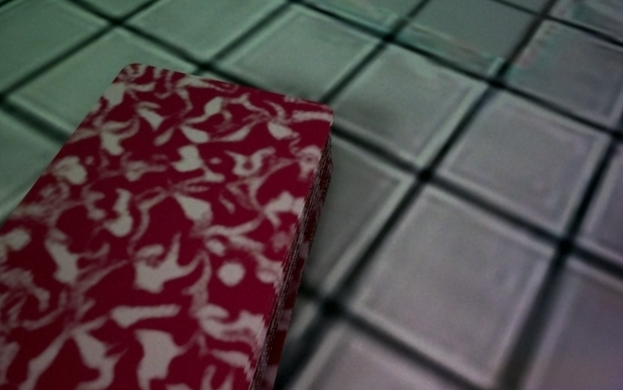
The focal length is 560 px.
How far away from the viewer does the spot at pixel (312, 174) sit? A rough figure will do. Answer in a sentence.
It's 5 inches away.

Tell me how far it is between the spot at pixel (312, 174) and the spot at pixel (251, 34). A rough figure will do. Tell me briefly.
Looks like 3 inches.

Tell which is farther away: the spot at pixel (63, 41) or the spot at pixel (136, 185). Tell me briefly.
Probably the spot at pixel (63, 41).

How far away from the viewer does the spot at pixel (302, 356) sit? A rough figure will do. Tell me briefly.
Roughly 5 inches from the viewpoint.

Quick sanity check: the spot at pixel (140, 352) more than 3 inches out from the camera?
Yes

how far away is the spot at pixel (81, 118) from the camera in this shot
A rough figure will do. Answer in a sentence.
It's roughly 6 inches from the lens.

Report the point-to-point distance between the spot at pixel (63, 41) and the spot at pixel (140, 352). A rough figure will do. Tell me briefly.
Roughly 5 inches.

